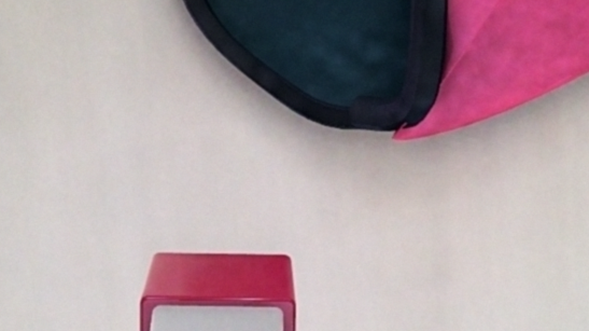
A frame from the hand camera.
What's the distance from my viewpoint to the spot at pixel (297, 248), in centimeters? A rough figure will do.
Estimated at 32 centimeters.

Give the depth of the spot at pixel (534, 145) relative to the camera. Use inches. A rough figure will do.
Around 12 inches.

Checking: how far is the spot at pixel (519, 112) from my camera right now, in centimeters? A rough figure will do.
I'd say 31 centimeters.

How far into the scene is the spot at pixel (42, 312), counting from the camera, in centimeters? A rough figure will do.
32 centimeters.

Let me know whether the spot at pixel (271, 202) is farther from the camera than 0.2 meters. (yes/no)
yes

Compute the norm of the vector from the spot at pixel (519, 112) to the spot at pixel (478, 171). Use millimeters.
Best guess: 14 millimeters.

